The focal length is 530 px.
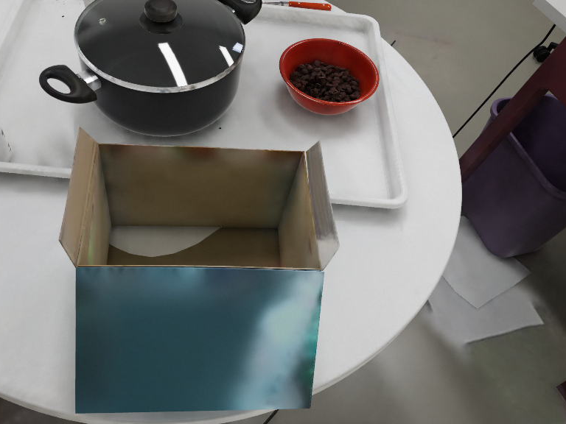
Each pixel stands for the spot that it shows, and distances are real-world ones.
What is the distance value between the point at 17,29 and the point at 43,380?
0.60m

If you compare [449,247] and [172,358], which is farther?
[449,247]

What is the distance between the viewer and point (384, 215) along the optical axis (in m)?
0.78

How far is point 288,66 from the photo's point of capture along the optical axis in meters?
0.88

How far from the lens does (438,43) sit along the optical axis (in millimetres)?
2351

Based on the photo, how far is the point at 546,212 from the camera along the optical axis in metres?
1.49

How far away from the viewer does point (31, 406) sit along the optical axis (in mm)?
555

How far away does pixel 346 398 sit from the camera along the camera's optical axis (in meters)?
1.37

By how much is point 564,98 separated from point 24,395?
123.7cm

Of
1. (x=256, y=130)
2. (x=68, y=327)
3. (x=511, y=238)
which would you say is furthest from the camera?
(x=511, y=238)

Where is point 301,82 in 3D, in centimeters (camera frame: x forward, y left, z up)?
(86.8, -2.9, 21.4)

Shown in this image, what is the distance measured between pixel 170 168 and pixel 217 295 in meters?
0.18

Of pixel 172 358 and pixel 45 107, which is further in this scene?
pixel 45 107

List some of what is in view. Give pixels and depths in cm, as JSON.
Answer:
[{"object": "blue box", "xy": [238, 345], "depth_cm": 50.9}, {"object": "red bowl", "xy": [360, 65], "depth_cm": 89.6}, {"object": "black pot", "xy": [175, 116], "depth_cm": 73.7}, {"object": "sheet", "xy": [472, 260], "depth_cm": 169.2}]

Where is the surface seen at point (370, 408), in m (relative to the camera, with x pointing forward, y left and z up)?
(1.370, -0.224, -0.505)

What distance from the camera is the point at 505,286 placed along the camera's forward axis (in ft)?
5.43

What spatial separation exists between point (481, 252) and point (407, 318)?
1.14 meters

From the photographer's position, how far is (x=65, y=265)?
0.65 meters
